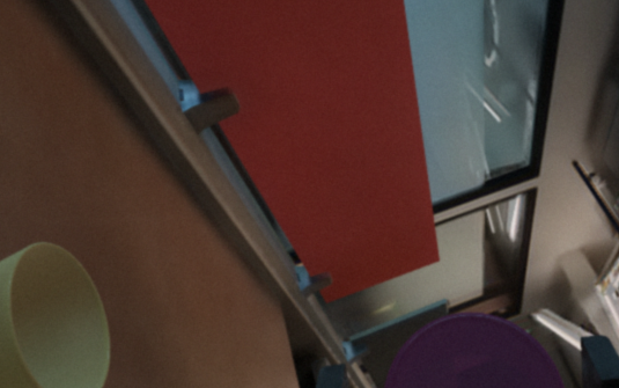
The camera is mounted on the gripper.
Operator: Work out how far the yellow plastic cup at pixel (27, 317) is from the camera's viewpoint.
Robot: Roughly 12.6 inches
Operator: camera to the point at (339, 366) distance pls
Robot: Roughly 6.7 inches
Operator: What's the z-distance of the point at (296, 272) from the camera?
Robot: Roughly 51.5 inches
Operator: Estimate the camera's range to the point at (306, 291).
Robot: Roughly 51.0 inches
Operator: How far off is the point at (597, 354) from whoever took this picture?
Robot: Roughly 5.8 inches
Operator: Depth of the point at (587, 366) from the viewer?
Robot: Roughly 6.0 inches
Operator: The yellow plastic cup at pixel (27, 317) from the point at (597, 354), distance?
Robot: Roughly 11.1 inches
